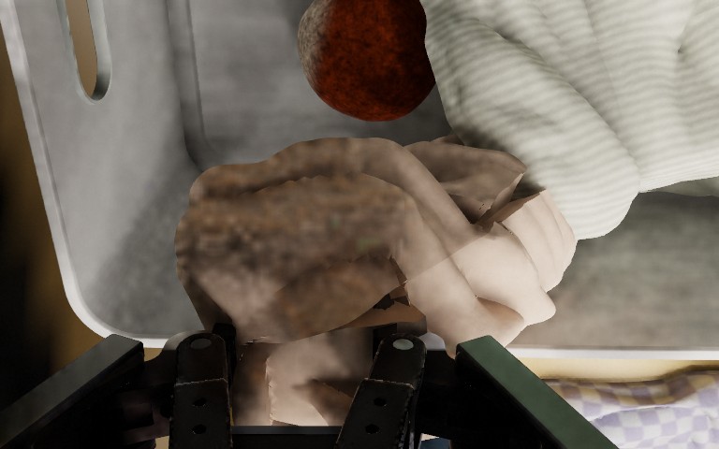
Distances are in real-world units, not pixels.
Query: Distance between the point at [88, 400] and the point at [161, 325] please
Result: 14.9 cm
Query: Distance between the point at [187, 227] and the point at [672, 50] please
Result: 22.7 cm
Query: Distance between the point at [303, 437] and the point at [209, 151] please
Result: 30.4 cm
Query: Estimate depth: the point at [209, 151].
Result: 42.1 cm
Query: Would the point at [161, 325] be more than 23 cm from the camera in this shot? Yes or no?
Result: yes
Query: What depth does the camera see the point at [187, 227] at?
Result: 16.6 cm
